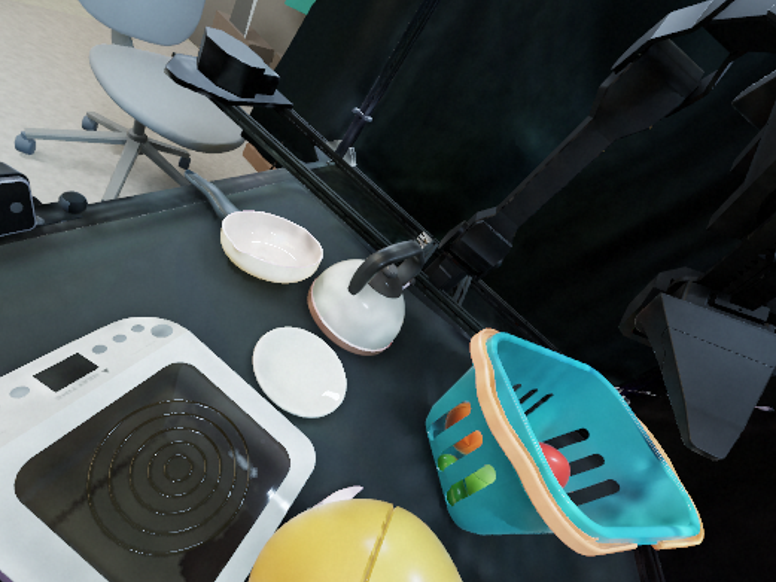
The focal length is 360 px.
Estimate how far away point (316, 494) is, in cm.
28.8
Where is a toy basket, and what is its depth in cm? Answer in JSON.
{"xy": [493, 355], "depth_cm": 31.3}
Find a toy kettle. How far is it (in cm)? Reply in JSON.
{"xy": [349, 325], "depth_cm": 39.0}
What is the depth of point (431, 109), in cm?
64.8
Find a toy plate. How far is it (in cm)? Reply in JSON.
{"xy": [315, 387], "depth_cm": 35.1}
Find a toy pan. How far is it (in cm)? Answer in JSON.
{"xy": [295, 246], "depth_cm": 45.5}
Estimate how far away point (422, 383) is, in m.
0.452
